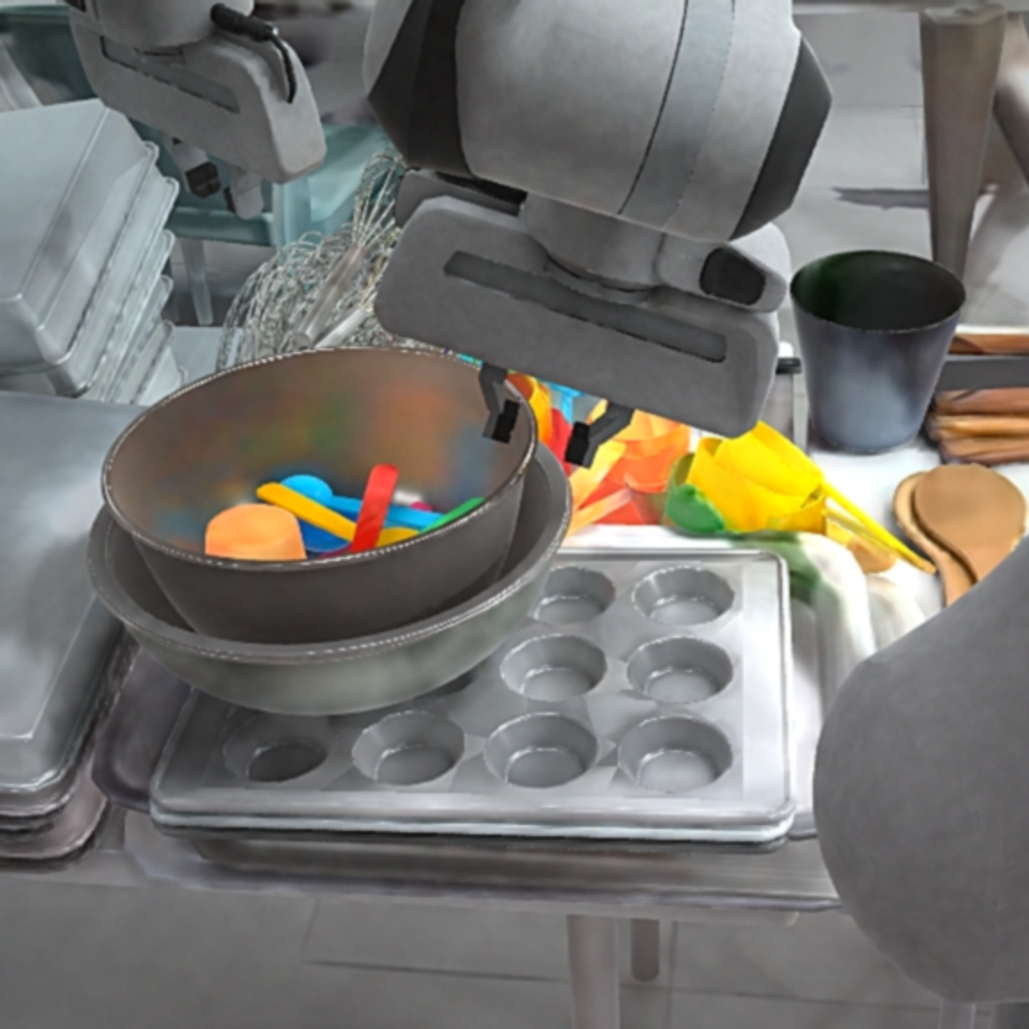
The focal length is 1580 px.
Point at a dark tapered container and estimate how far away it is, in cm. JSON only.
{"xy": [861, 318], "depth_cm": 121.0}
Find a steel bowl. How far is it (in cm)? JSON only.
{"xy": [361, 686], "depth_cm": 77.6}
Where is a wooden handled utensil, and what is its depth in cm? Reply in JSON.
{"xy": [1003, 449], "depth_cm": 115.1}
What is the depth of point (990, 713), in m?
0.39
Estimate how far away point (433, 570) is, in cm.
77.8
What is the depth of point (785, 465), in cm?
99.1
